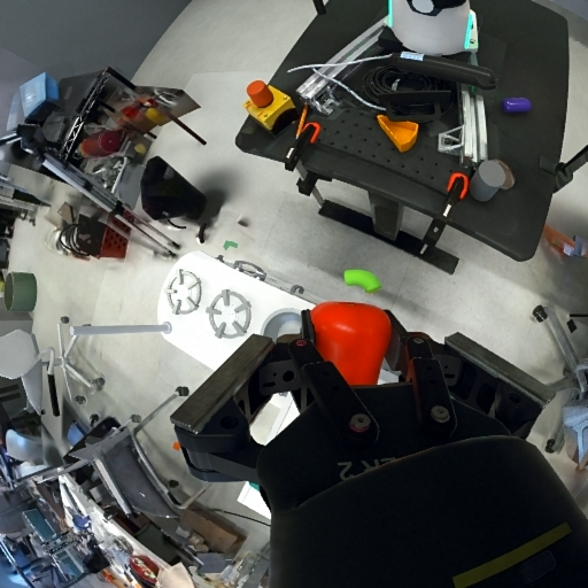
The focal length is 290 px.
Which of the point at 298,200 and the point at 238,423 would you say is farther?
the point at 298,200

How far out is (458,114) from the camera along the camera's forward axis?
1.256 ft

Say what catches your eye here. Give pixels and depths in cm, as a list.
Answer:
- yellow emergency stop box [280, 108]: 44.2 cm
- long black cylinder [488, 82]: 30.0 cm
- orange yellow wedge dish [404, 134]: 41.2 cm
- grey cylinder [488, 179]: 33.1 cm

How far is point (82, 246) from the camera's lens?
1386 millimetres

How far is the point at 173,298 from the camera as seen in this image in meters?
0.87

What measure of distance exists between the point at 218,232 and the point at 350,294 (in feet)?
2.25

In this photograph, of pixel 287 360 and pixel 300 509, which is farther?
pixel 287 360

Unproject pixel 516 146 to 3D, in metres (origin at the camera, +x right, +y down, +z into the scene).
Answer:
(0.398, -0.264, 0.365)

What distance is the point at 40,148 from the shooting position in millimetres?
622

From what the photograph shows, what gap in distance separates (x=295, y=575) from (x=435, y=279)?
1166 millimetres

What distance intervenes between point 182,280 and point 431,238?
2.331 ft

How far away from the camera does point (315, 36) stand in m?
0.49

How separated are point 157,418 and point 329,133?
1.63 m

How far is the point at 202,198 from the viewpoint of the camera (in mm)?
1314

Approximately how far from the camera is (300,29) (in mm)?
1269

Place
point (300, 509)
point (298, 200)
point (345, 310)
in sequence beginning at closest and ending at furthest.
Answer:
point (300, 509) → point (345, 310) → point (298, 200)

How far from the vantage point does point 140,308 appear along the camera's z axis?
148.5 cm

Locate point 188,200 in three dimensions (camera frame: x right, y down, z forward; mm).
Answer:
(-474, -422, 1208)
